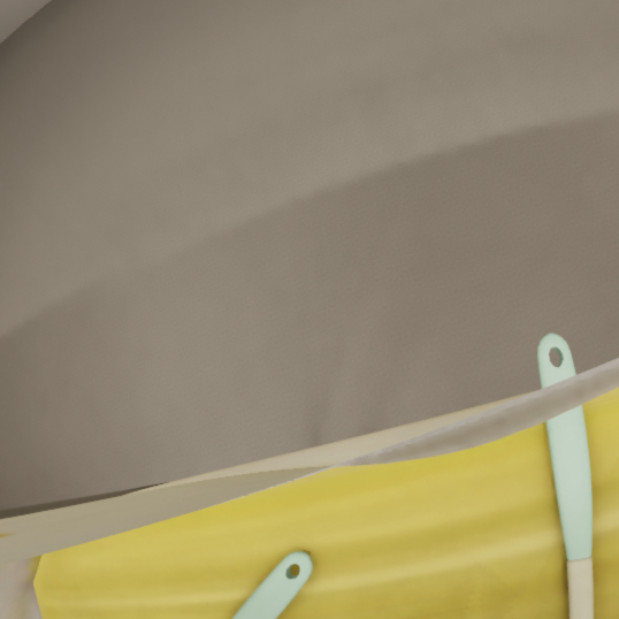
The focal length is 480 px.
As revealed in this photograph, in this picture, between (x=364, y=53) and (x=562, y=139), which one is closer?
(x=562, y=139)

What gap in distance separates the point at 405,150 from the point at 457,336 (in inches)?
18.02

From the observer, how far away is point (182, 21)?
1.49 m

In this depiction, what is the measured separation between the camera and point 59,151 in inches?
60.70

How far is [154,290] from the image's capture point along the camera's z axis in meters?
1.24

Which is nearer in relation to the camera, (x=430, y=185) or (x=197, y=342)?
(x=430, y=185)

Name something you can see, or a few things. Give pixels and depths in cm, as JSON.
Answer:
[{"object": "gray ladle", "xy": [272, 606], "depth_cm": 22.9}]

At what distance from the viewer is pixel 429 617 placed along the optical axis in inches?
8.18

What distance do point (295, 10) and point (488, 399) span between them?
1252mm

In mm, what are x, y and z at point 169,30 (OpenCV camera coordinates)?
(-494, -1011, 1495)

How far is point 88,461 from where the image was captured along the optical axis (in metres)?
1.20

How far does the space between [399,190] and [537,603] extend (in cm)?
97.5

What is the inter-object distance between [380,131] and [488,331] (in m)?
0.55

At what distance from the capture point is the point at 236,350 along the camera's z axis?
111.3cm

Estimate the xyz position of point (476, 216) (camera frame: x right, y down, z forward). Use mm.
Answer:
(356, -210, 996)

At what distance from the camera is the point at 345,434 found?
3.230 ft

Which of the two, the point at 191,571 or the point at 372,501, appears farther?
the point at 191,571

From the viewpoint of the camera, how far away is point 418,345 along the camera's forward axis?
3.203 ft
